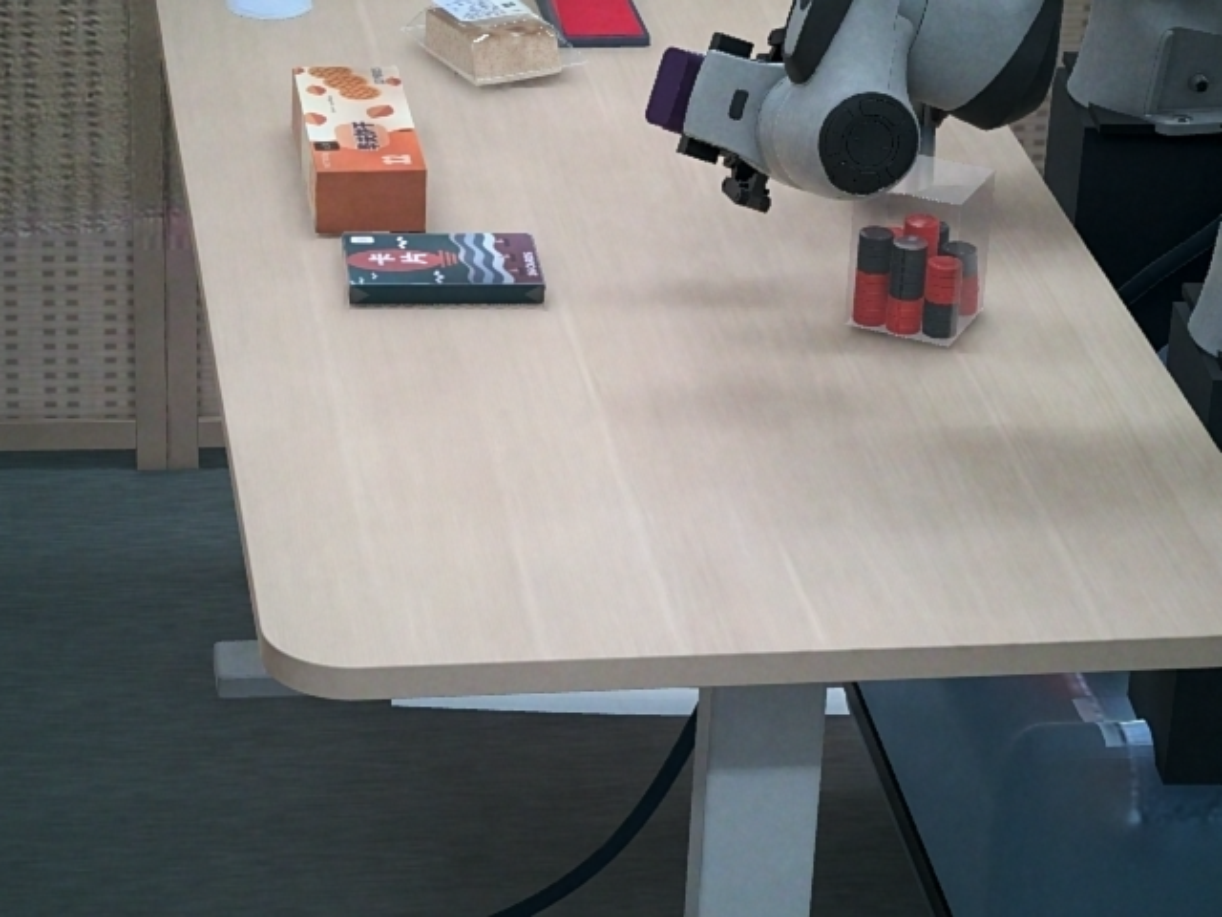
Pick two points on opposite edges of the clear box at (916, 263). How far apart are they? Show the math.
Actual size ≈ 13.7 cm
Edge pixels: (910, 338), (927, 156)
Apparent size = √((927 − 910)² + (338 − 156)²) = 183 px
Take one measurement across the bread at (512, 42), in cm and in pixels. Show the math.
Actual size ≈ 13.6 cm
Edge pixels: (418, 42), (568, 42)
Apparent size = 568 − 418 = 150 px
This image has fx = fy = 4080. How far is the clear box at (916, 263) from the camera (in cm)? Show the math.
Depth = focal length × actual size / apparent size = 4080 × 13.7 / 183 = 305.4 cm
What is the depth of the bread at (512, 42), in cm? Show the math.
Depth = focal length × actual size / apparent size = 4080 × 13.6 / 150 = 369.9 cm
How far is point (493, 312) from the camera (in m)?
3.051
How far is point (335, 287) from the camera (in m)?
3.078
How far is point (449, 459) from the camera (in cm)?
282.6
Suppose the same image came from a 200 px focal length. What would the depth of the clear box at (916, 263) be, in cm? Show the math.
Depth = focal length × actual size / apparent size = 200 × 13.7 / 183 = 15.0 cm
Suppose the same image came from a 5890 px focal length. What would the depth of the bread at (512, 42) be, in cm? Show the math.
Depth = focal length × actual size / apparent size = 5890 × 13.6 / 150 = 534.0 cm
